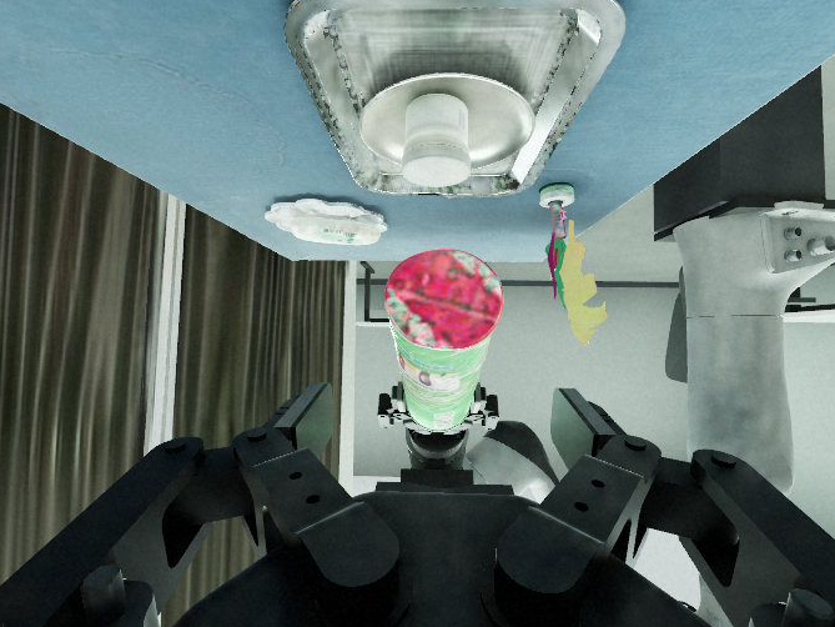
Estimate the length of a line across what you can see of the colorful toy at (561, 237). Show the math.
True size: about 18.2 cm
Edge pixels: (546, 184), (590, 335)
Size in pixels = sqrt((590 - 546)^2 + (335 - 184)^2) = 157 px
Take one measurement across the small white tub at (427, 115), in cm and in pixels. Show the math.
True size: about 4.6 cm
Edge pixels: (405, 124), (468, 124)
Size in pixels = 468 - 405 = 63 px
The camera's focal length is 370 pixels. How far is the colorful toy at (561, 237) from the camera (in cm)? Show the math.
Distance from the camera = focal length * true size / size in pixels = 370 * 18.2 / 157 = 42.9 cm
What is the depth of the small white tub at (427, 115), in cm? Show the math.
Distance from the camera = focal length * true size / size in pixels = 370 * 4.6 / 63 = 27.0 cm
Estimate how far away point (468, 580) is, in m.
0.061
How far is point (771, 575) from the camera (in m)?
0.067
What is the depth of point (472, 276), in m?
0.228
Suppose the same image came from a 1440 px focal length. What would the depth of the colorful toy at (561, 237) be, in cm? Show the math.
Distance from the camera = focal length * true size / size in pixels = 1440 * 18.2 / 157 = 166.9 cm
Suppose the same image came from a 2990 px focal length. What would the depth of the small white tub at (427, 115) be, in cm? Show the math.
Distance from the camera = focal length * true size / size in pixels = 2990 * 4.6 / 63 = 218.3 cm
